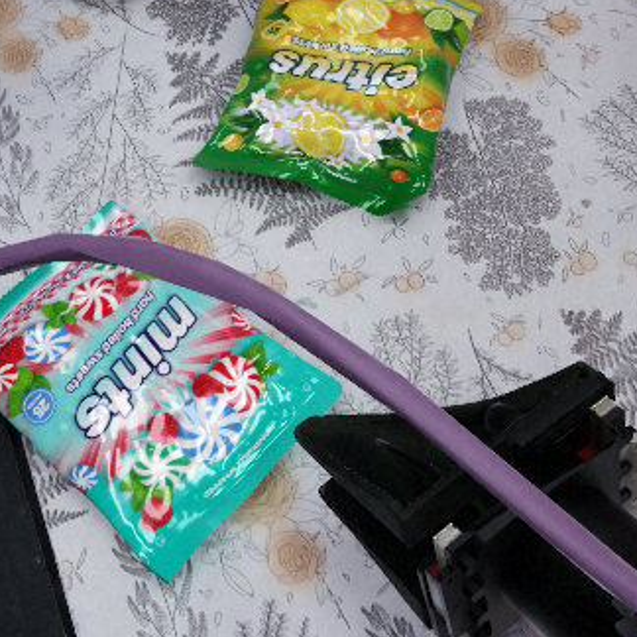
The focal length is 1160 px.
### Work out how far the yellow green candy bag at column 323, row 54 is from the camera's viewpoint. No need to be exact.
0.69 m

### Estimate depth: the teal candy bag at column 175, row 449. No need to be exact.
0.59 m

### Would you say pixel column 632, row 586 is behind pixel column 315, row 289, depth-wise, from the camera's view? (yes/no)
no

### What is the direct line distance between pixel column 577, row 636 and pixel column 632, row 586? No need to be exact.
0.21 m

